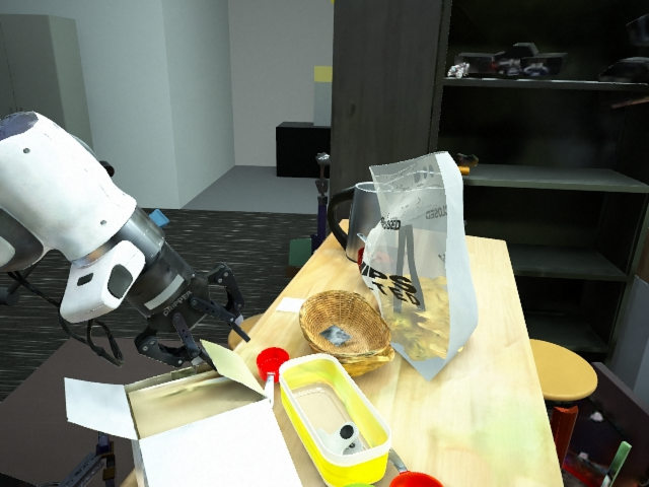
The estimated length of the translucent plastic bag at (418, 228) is 18.1 in.
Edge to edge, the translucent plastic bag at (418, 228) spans 8.5 in.
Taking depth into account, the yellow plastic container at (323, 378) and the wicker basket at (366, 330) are 6.5 in apart.
